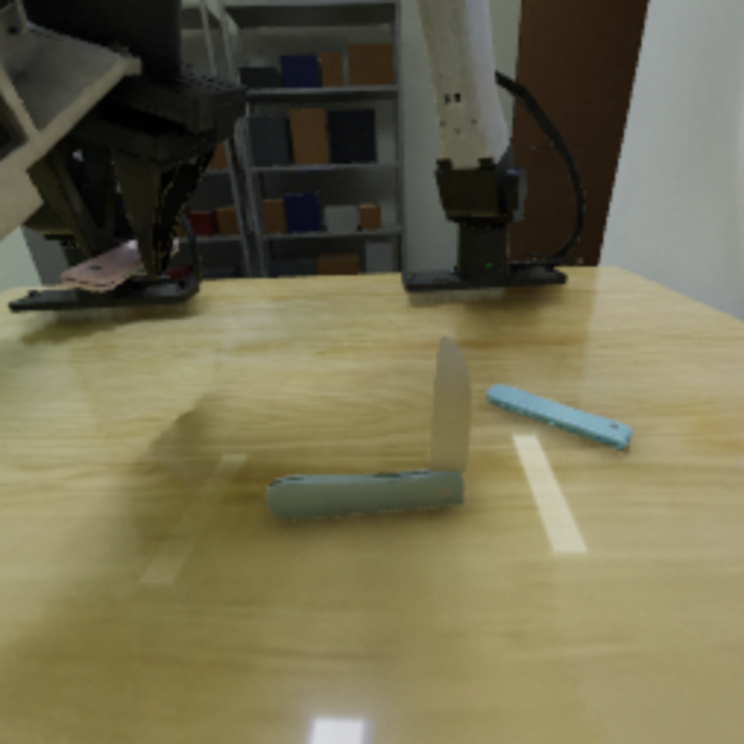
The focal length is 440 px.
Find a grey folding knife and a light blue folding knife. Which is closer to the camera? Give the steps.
Grey folding knife: at (437, 493), depth ≈ 20.1 cm
Light blue folding knife: at (572, 423), depth ≈ 25.6 cm
Depths: 20.1 < 25.6
Answer: grey folding knife
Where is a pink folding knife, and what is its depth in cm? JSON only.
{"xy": [103, 279], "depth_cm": 21.1}
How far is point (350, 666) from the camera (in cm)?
14.2
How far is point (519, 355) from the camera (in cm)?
37.3
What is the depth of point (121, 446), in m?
0.266
